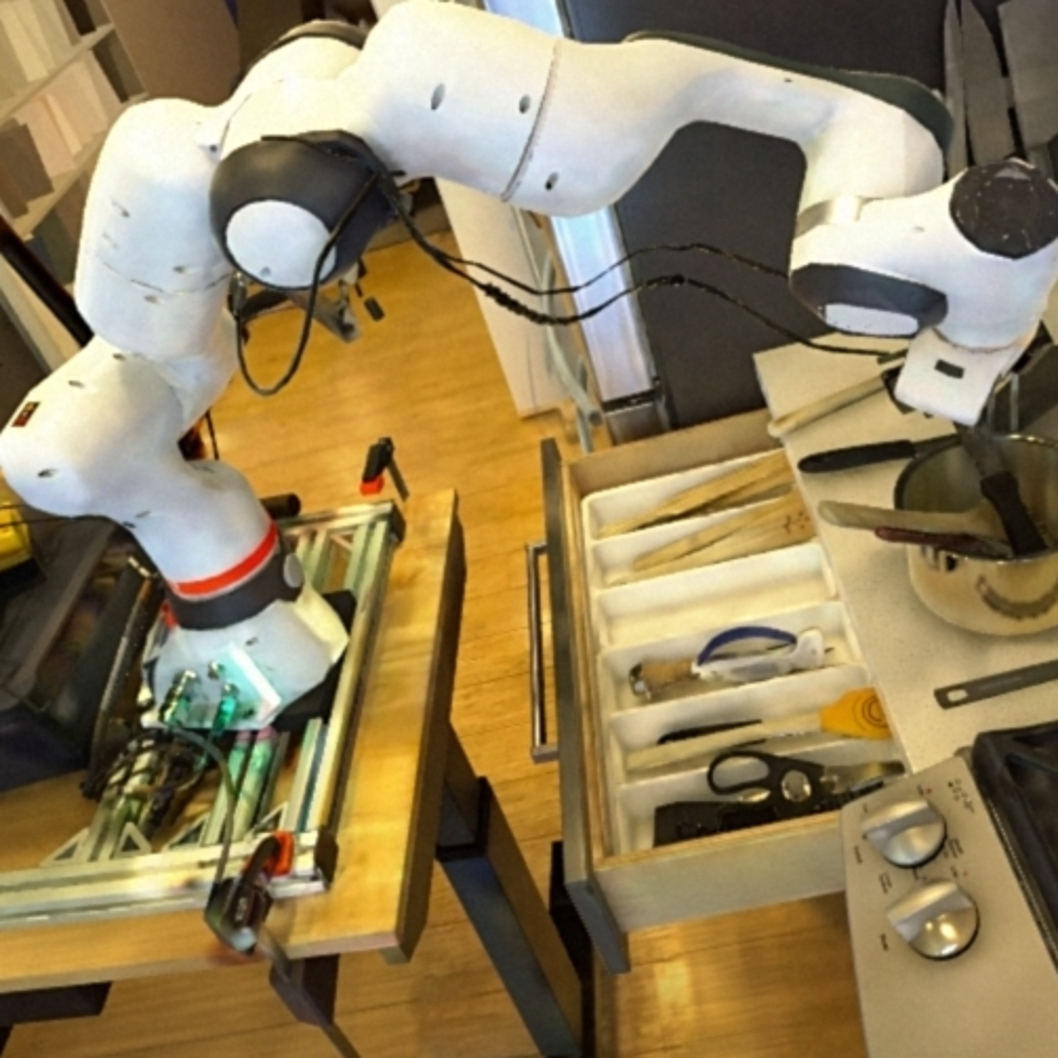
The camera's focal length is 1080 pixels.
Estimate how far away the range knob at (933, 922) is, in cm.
75.7
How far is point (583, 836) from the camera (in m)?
0.947
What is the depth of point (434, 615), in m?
1.192
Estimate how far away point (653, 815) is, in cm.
107.1
